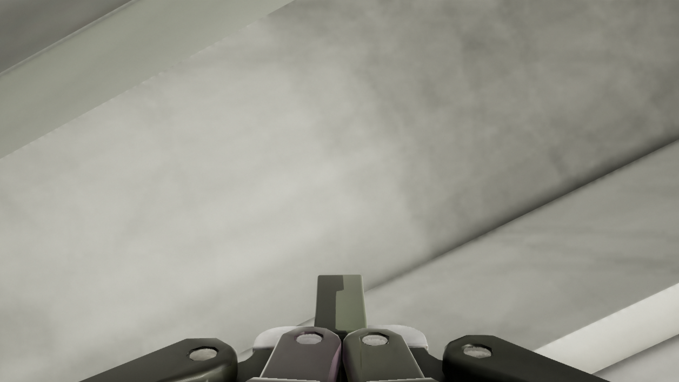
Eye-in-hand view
Where along the depth axis is the spot at (26, 151), counting from the camera? Use a full sentence. Looking through the camera, the spot at (26, 151) is about 22.6 cm away.
Camera-to-spot at (524, 109) range? Use a full sentence. Seen from the camera, the spot at (524, 109) lies at a depth of 22.1 cm.
The spot at (165, 334) is how far from the camera? Use a full sentence. The spot at (165, 334) sits 23.7 cm from the camera.
